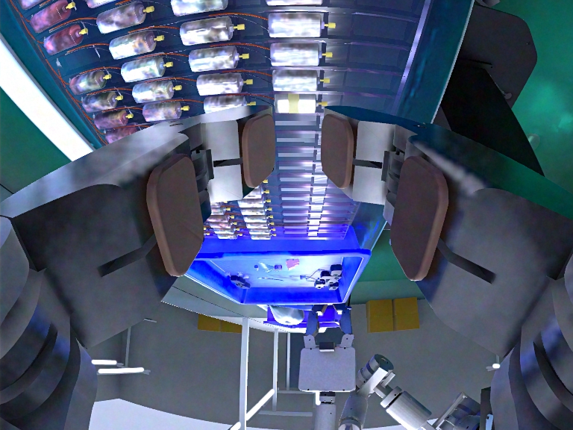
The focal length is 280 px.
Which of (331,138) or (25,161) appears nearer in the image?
(331,138)

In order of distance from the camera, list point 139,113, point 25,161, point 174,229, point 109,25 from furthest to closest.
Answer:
1. point 25,161
2. point 139,113
3. point 109,25
4. point 174,229

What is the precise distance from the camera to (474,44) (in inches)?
21.35

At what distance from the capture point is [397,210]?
75mm

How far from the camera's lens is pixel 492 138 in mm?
485

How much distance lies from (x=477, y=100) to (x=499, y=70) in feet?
0.785

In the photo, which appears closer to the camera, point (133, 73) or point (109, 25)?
point (109, 25)

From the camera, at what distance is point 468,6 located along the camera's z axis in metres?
0.102

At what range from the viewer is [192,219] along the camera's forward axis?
7.4 centimetres

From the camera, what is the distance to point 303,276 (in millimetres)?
610

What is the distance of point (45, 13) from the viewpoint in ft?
0.244

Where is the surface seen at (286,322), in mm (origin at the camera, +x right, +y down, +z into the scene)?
(1, 399, 988)

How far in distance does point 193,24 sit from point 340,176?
0.096m

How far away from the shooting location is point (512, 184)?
4.2 cm

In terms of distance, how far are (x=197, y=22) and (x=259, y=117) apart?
0.055m

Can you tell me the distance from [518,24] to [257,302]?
1063mm

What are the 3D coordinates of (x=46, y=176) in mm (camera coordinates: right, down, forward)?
(-58, -9, 50)

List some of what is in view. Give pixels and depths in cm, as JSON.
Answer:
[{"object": "silver cylinder", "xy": [302, 102], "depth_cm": 14.5}, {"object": "silver motor", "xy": [287, 25], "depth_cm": 10.2}, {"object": "white rail", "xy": [57, 124], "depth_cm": 18.3}]
